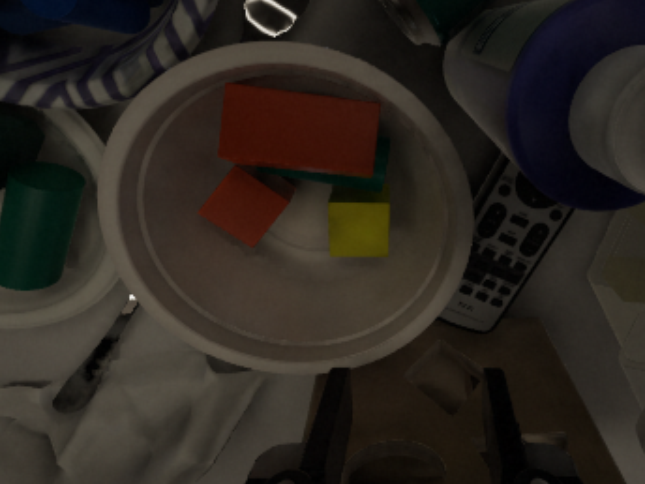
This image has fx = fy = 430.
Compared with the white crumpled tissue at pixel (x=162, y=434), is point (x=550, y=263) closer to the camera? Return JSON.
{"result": true}
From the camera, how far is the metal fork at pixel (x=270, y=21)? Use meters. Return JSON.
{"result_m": 0.206}
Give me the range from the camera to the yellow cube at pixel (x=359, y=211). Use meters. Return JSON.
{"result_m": 0.210}
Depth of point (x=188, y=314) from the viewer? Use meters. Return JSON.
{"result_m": 0.226}
